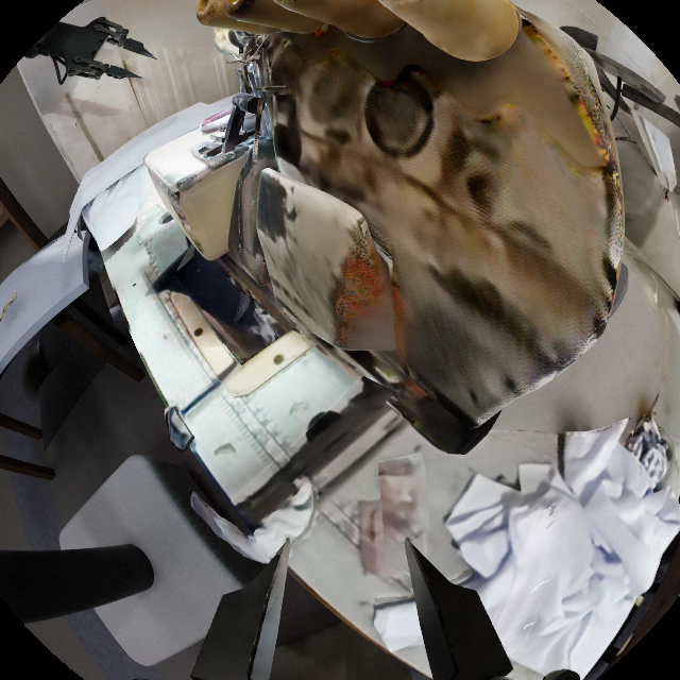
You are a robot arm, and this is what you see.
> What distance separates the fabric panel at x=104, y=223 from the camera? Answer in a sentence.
Measured from the camera, the fabric panel at x=104, y=223 is 25.9 centimetres away.
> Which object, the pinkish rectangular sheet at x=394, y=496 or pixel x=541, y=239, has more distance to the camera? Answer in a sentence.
Given the pinkish rectangular sheet at x=394, y=496 and pixel x=541, y=239, the farther one from the lens is the pinkish rectangular sheet at x=394, y=496.
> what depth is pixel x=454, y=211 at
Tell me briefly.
Pixel x=454, y=211 has a depth from the camera of 8.5 centimetres.
